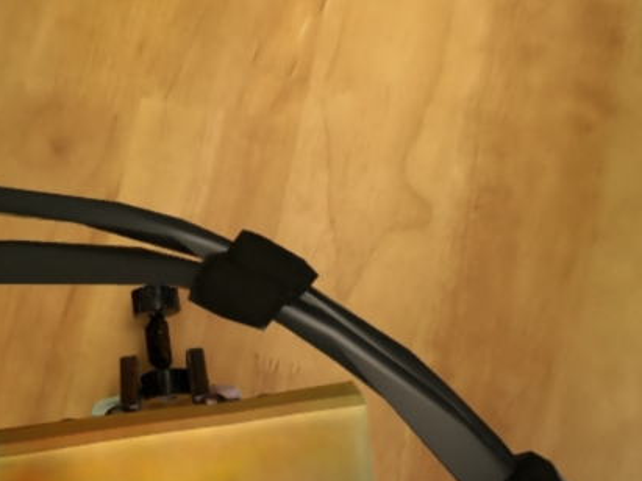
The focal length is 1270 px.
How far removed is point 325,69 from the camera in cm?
62.1

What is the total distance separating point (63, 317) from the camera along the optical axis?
580 mm

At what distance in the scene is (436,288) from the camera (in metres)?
0.604

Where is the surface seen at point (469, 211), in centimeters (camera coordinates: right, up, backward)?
(7.1, 1.4, -61.4)

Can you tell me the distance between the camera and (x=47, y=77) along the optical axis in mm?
603

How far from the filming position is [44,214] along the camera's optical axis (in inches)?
8.85

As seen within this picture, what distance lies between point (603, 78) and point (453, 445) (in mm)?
444

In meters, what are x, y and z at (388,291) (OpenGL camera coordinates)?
(0.032, -0.024, -0.601)

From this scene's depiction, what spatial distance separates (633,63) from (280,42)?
0.178 meters

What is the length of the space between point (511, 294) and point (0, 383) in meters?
0.241

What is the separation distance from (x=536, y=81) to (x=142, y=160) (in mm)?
198

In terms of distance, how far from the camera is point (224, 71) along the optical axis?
61.5 cm

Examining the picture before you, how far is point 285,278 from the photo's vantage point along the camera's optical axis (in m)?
0.221

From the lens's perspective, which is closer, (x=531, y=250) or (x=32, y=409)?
(x=32, y=409)

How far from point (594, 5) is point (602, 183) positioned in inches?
3.66

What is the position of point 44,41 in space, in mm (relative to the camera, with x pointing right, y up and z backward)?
(-132, 95, -607)

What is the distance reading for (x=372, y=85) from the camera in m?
0.622

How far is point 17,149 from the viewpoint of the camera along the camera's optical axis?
0.594m

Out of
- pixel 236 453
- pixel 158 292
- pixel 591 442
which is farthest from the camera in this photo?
pixel 591 442

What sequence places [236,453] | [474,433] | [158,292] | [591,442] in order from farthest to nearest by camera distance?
[591,442]
[158,292]
[236,453]
[474,433]

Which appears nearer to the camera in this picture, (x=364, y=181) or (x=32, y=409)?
(x=32, y=409)

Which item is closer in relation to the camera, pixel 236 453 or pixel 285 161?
pixel 236 453

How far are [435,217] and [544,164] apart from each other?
6.2cm
